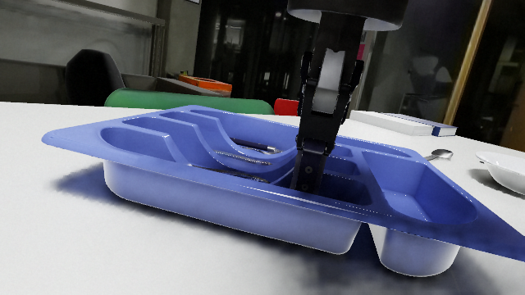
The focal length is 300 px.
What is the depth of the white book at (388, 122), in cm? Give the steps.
True size ≈ 28.1 cm
Endpoints: (350, 113), (431, 133)
Size in the image = √((431 − 350)² + (133 − 113)²) = 83 px
Distance = focal length × true size / size in the image = 300 × 28.1 / 83 = 101.6 cm
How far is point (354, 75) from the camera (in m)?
0.193
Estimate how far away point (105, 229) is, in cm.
20.2
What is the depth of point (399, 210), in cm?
32.4
